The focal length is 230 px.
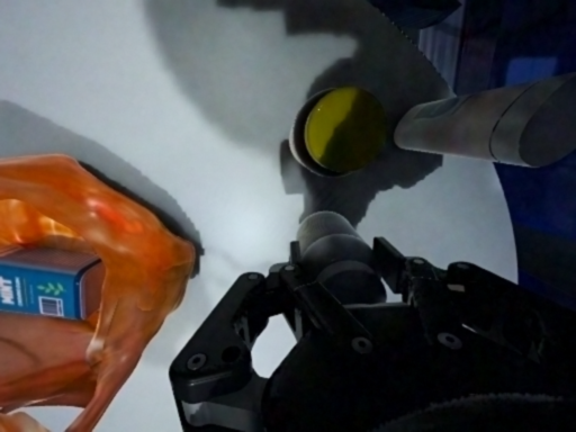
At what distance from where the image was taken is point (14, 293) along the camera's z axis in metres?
0.202

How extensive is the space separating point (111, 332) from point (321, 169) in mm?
183

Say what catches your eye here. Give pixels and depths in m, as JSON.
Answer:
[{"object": "pale pinkish bottle", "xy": [433, 125], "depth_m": 0.157}]

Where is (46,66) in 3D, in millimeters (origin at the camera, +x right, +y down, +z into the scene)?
(-206, -127, 195)

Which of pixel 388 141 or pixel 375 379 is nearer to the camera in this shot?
pixel 375 379

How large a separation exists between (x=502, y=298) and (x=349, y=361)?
2.99 inches

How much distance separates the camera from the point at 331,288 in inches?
5.00

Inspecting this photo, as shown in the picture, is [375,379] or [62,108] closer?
[375,379]

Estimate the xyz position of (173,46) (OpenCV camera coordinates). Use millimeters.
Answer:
(-96, -142, 192)

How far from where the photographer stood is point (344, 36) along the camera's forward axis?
192mm

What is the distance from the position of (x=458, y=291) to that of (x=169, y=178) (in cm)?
23.6

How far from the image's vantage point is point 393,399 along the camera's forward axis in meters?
0.058

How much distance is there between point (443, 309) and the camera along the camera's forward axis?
0.078 m

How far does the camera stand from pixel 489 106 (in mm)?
119

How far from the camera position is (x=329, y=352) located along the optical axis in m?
0.072

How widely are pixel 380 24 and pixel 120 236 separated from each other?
28.2cm

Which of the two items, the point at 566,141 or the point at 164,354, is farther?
the point at 164,354

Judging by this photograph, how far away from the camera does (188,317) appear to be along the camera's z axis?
26.9cm
